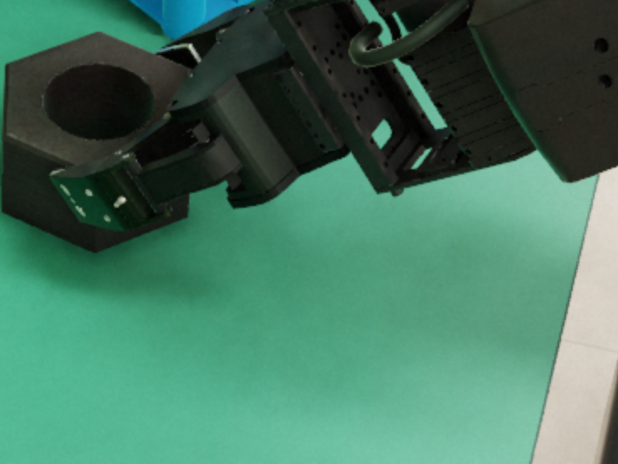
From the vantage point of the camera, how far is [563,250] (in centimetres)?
135.3

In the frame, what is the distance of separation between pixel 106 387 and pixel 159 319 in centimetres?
4.8

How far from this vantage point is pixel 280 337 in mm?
1299

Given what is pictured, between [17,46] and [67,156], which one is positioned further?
[17,46]

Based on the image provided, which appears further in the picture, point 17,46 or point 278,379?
point 17,46

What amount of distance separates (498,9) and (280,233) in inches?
10.29

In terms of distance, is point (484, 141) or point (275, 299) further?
point (275, 299)

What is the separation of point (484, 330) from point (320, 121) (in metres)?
0.145

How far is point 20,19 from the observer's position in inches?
56.43

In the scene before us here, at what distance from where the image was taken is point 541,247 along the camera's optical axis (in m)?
1.353

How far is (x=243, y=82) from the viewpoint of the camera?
123.5 cm

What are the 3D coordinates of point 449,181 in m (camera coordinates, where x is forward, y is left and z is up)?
(1.379, -0.066, 0.024)

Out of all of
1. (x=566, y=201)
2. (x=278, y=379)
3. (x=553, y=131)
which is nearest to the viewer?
(x=553, y=131)

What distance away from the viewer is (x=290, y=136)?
1.244m

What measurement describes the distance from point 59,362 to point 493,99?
0.773ft

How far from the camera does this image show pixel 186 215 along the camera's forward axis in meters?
1.343

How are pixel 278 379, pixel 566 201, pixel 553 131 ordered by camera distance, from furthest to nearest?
pixel 566 201 → pixel 278 379 → pixel 553 131

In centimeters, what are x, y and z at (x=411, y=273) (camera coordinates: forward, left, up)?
(133.4, -4.7, -1.9)

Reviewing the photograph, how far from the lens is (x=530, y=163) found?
1392 millimetres

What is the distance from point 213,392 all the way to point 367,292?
0.312 feet

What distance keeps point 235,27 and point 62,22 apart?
0.572 ft

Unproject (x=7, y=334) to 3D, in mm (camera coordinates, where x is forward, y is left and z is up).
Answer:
(1287, 133, -45)

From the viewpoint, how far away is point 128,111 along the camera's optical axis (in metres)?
1.358
